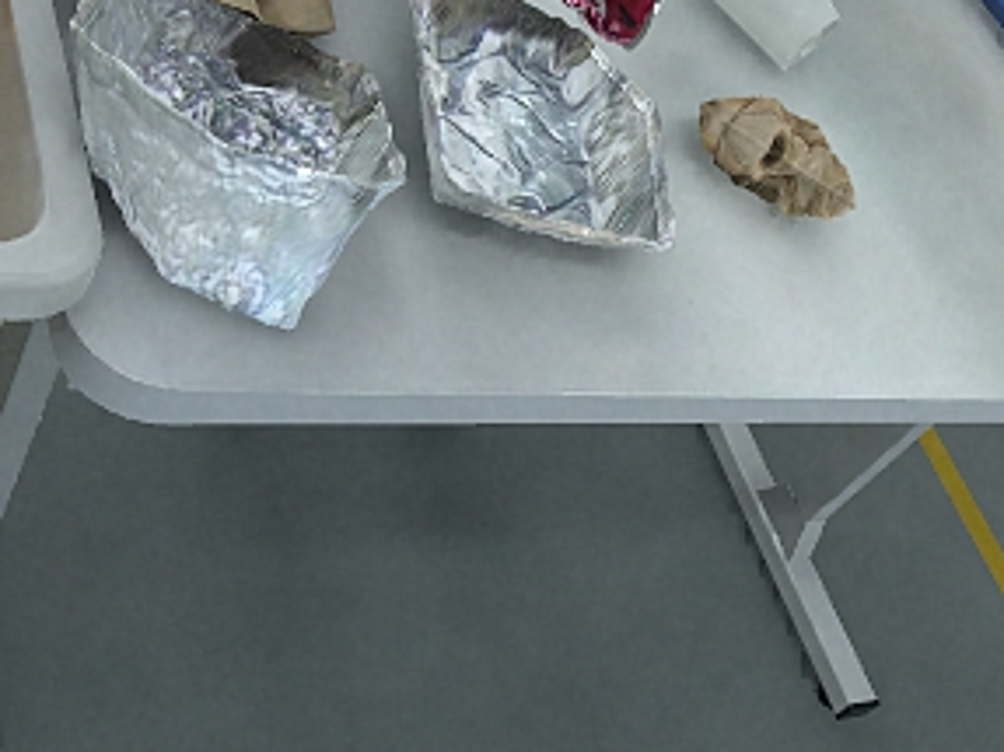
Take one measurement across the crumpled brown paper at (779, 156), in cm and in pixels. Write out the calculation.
Real span ≈ 11.4 cm
Edges: (703, 105), (854, 206)
Span in the image = √((854 - 703)² + (206 - 105)²) = 182 px
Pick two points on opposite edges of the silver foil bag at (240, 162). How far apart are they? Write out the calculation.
Real span ≈ 12.4 cm
Edges: (80, 92), (363, 216)
Span in the image = √((363 - 80)² + (216 - 92)²) = 309 px
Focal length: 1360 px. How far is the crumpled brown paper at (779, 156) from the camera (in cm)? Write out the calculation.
Depth = focal length × real span / span in the image = 1360 × 11.4 / 182 = 85.2 cm
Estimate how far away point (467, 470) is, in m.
1.65
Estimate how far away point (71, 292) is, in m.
0.55
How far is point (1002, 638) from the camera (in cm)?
197.1
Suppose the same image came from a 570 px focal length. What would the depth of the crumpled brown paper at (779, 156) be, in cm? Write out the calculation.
Depth = focal length × real span / span in the image = 570 × 11.4 / 182 = 35.7 cm
